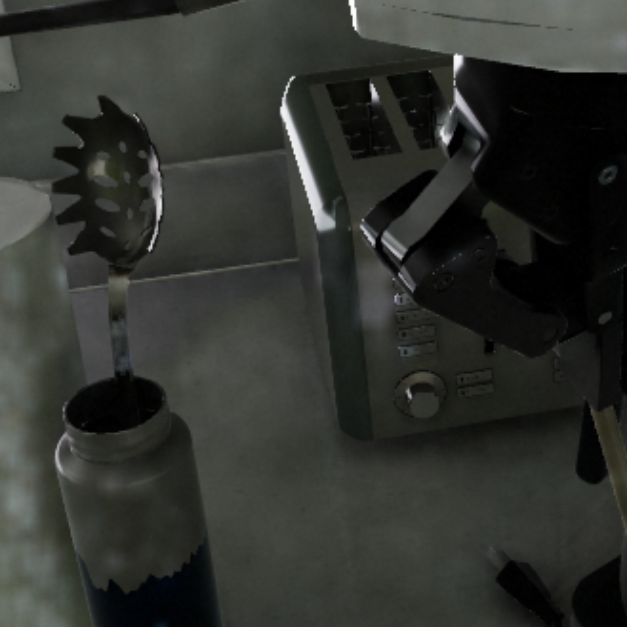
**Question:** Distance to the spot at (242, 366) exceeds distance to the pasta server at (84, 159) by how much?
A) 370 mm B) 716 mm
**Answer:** A

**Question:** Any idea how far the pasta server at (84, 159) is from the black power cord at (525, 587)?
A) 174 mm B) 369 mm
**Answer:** B

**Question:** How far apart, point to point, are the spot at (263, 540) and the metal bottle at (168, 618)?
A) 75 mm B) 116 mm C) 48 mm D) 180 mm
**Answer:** D

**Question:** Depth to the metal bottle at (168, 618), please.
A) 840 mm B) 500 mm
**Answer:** A

